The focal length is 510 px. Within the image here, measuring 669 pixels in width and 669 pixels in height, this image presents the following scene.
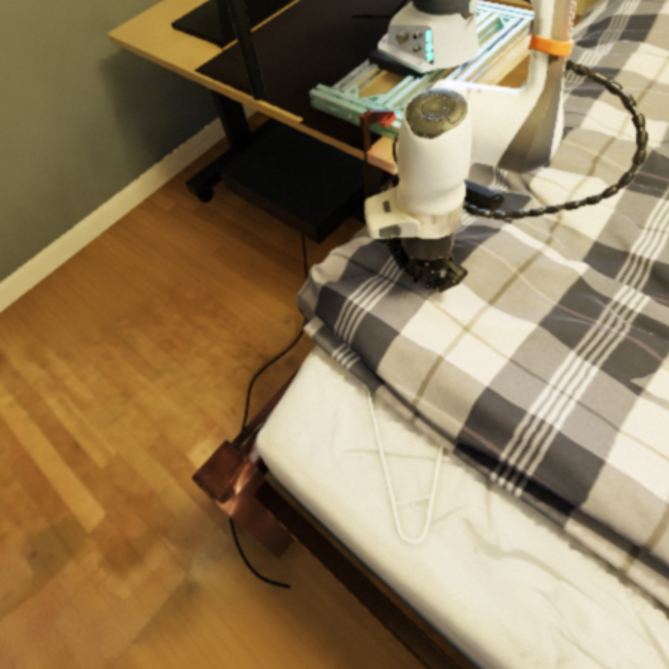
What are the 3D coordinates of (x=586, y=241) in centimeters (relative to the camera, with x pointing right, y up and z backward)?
(45.7, 17.4, -96.1)

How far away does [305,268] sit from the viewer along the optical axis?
174.2 centimetres

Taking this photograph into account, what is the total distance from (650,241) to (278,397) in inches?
29.10

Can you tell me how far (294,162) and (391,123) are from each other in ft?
2.809

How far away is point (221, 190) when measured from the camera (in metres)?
2.094

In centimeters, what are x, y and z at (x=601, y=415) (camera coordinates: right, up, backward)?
(36.1, -10.7, -74.6)

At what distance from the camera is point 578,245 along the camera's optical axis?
3.155ft

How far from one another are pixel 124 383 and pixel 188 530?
21.14 inches

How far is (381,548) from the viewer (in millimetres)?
755

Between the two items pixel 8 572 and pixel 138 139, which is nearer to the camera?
pixel 8 572

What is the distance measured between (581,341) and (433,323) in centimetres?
21.7

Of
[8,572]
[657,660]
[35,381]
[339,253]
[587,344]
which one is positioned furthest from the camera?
[35,381]

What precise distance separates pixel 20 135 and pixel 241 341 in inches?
40.69

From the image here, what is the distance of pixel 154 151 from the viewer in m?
2.050

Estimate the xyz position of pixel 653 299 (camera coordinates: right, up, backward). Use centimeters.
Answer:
(52.0, 6.2, -88.2)

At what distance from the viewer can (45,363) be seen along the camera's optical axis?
1.732 metres

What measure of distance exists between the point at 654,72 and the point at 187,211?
161.1 cm

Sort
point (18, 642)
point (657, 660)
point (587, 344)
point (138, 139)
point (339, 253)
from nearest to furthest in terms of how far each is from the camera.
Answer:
point (657, 660)
point (587, 344)
point (339, 253)
point (18, 642)
point (138, 139)

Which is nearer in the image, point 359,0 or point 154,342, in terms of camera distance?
point 359,0

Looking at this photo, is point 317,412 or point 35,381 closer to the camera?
point 317,412

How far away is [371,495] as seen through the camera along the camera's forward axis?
0.786m

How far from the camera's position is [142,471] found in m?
1.496

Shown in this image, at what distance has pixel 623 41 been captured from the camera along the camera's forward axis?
4.229ft
